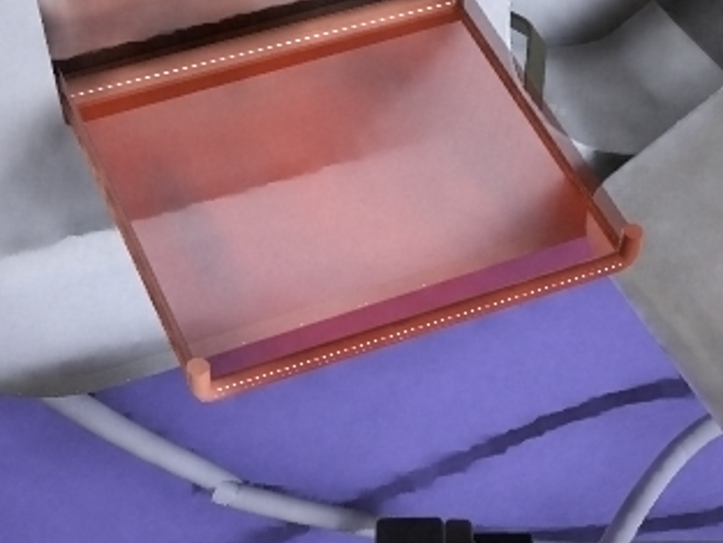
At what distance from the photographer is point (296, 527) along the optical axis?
230 millimetres

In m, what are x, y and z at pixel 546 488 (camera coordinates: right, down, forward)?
(0.029, 0.034, 0.249)

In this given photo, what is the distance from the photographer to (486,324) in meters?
0.219

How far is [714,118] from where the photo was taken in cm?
14.0

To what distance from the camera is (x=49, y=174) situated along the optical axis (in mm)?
125

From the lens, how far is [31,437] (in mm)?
199

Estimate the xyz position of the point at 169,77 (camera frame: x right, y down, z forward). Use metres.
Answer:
(-0.014, -0.015, 0.124)

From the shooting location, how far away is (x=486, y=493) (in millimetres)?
243

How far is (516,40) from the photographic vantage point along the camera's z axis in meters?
0.159

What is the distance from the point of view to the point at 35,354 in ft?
0.444

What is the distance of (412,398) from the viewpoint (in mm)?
223
